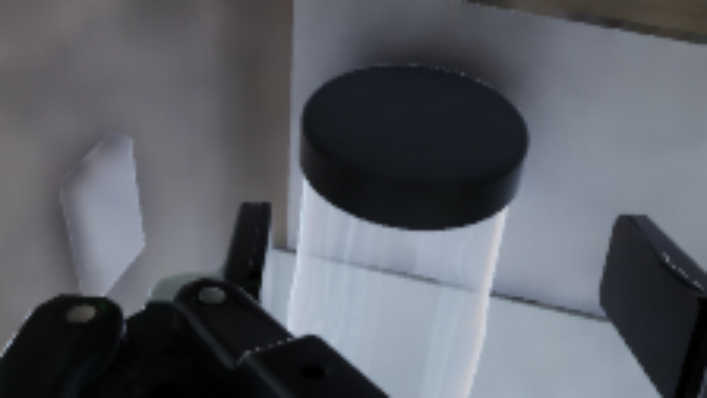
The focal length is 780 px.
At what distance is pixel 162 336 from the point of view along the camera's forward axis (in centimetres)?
11.5

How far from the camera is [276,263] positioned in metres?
0.248

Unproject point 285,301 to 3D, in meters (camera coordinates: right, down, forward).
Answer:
(-0.023, 0.034, 0.258)

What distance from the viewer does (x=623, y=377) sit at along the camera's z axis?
242 mm

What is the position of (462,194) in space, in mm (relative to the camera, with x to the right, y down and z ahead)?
(22, -1, 160)

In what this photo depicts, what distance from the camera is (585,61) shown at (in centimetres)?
18.9

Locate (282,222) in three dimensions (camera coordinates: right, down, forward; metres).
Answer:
(-0.023, 0.007, 0.243)

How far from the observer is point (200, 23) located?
19.0 centimetres

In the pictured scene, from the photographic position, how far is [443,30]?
19.2cm

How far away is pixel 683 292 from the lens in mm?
137

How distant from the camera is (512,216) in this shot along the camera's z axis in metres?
0.220

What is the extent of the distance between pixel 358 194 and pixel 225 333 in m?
0.061

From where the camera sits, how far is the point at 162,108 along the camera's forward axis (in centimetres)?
18.5
